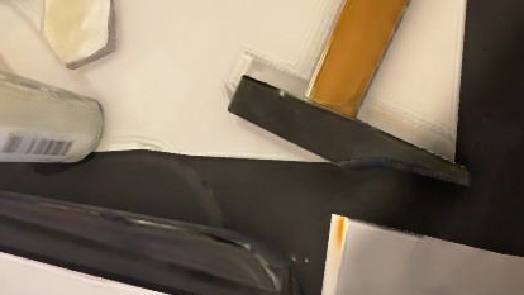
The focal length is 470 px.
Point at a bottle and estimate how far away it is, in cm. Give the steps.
Pixel: (23, 128)
Endpoints: (8, 72), (8, 161)
Apparent size = 161 − 72 = 89 px
Actual size ≈ 3.8 cm
Depth = focal length × actual size ÷ apparent size = 470 × 3.8 ÷ 89 = 20.1 cm
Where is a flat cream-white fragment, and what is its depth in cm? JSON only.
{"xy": [76, 6], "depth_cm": 23.5}
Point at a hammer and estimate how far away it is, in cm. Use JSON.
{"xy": [351, 53], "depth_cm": 16.5}
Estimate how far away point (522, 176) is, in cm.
15.8
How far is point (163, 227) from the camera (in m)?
0.193
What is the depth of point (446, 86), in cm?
16.6
